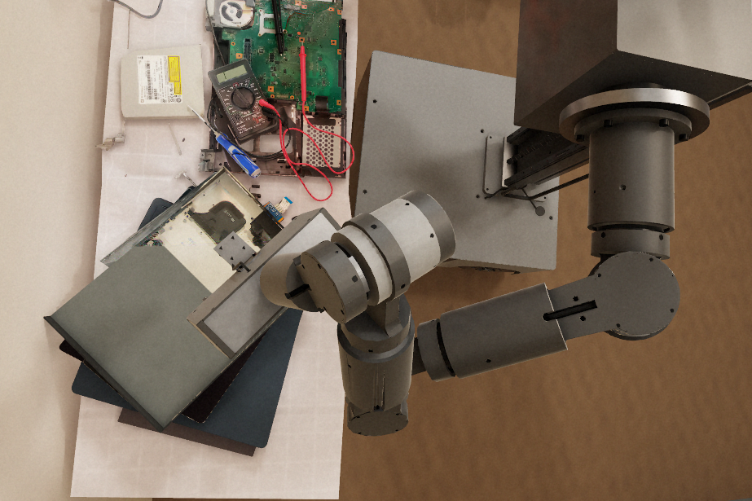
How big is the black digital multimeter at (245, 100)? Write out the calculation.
True span ≈ 12.5 cm
Endpoints: (228, 64), (260, 132)
Span in pixels = √((260 − 228)² + (132 − 64)²) = 75 px
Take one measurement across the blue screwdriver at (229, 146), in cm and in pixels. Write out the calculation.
True span ≈ 17.1 cm
Endpoints: (187, 104), (259, 176)
Span in pixels = √((259 − 187)² + (176 − 104)²) = 102 px
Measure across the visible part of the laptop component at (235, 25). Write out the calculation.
True span ≈ 6.7 cm
Endpoints: (212, 24), (252, 26)
Span in pixels = √((252 − 212)² + (26 − 24)²) = 40 px
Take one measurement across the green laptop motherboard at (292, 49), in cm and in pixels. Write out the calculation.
True span ≈ 19.3 cm
Endpoints: (229, 46), (341, 52)
Span in pixels = √((341 − 229)² + (52 − 46)²) = 112 px
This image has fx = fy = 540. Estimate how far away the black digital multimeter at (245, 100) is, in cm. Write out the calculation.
Distance from the camera = focal length × true span ÷ span in pixels = 540 × 12.5 ÷ 75 = 90.0 cm
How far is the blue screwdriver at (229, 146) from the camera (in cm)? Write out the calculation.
Distance from the camera = focal length × true span ÷ span in pixels = 540 × 17.1 ÷ 102 = 90.5 cm
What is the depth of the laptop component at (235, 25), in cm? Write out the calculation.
Distance from the camera = focal length × true span ÷ span in pixels = 540 × 6.7 ÷ 40 = 90.5 cm
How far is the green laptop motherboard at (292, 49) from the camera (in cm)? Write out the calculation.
Distance from the camera = focal length × true span ÷ span in pixels = 540 × 19.3 ÷ 112 = 93.1 cm
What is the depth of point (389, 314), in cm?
41.7
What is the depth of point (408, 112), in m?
1.471
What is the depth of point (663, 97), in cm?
57.2
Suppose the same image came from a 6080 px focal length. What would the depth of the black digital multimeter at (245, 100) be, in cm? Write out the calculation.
Distance from the camera = focal length × true span ÷ span in pixels = 6080 × 12.5 ÷ 75 = 1013.3 cm
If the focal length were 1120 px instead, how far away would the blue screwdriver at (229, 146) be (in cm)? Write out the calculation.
Distance from the camera = focal length × true span ÷ span in pixels = 1120 × 17.1 ÷ 102 = 187.8 cm
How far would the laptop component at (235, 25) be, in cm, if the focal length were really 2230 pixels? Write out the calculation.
Distance from the camera = focal length × true span ÷ span in pixels = 2230 × 6.7 ÷ 40 = 373.5 cm
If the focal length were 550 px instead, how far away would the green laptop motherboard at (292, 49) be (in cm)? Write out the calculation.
Distance from the camera = focal length × true span ÷ span in pixels = 550 × 19.3 ÷ 112 = 94.8 cm
